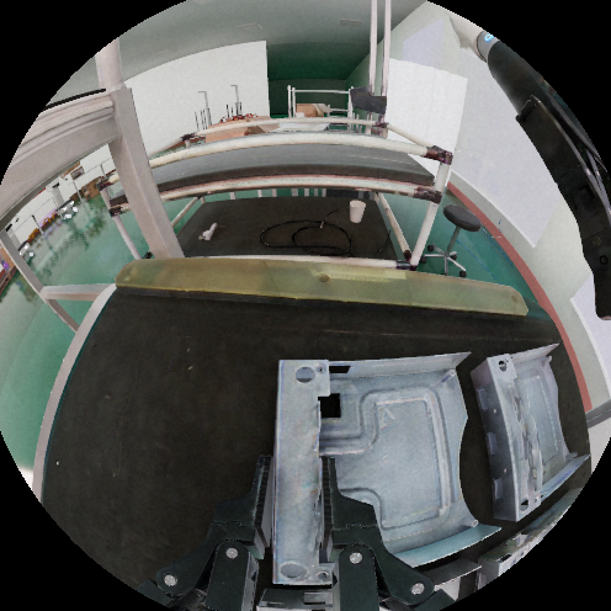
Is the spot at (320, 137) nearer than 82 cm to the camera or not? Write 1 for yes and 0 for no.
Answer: 1
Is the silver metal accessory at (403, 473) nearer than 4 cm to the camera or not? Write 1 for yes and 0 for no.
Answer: 0
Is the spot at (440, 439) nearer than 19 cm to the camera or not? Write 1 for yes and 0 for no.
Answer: 1
